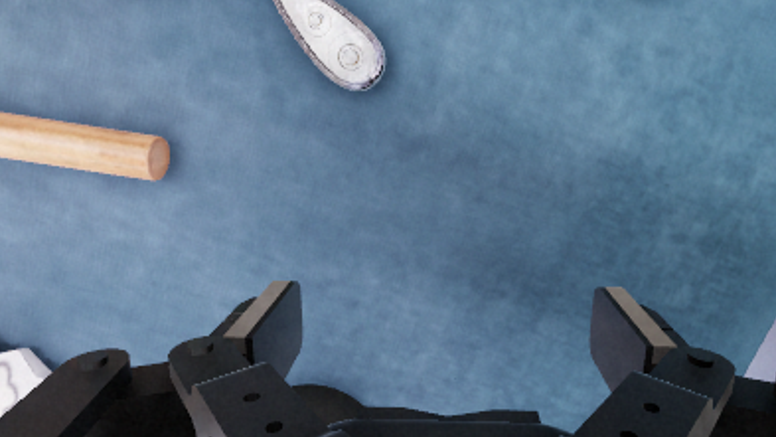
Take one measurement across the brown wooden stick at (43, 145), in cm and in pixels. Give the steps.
Real span ≈ 2.6 cm
Edges: (41, 163), (48, 119)
Span in pixels = √((48 - 41)² + (163 - 119)²) = 45 px
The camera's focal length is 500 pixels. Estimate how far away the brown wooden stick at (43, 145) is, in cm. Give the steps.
Depth = focal length · real span / span in pixels = 500 · 2.6 / 45 = 28.9 cm
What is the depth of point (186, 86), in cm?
30.2
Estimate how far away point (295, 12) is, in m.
0.280
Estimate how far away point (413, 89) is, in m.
0.299
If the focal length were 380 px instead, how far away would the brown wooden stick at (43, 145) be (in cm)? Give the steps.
Depth = focal length · real span / span in pixels = 380 · 2.6 / 45 = 22.0 cm
